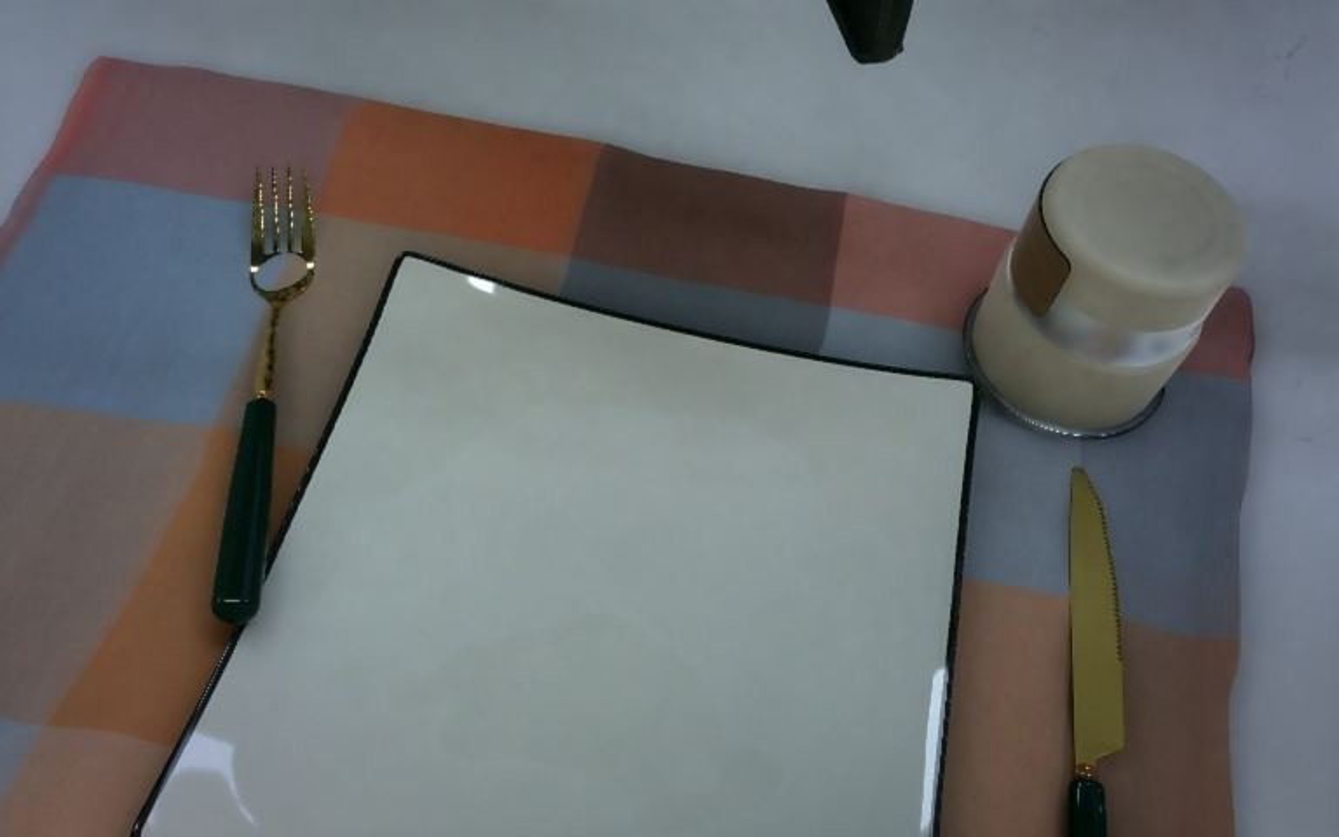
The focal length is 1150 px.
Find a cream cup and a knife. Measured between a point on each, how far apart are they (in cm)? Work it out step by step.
Cream cup: at (1095, 363), depth ≈ 39.2 cm
Knife: at (1085, 574), depth ≈ 39.2 cm
Difference across the image ≈ 7.2 cm
Depth difference = 39.2 - 39.2 = 0.0 cm
Straight-line distance = √(difference across the image² + depth difference²) = √(7.2² + 0.0²) = 7.2 cm
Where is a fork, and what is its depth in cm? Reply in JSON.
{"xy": [250, 503], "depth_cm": 36.4}
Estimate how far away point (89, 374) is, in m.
0.412
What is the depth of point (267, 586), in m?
0.358
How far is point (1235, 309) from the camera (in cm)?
45.6
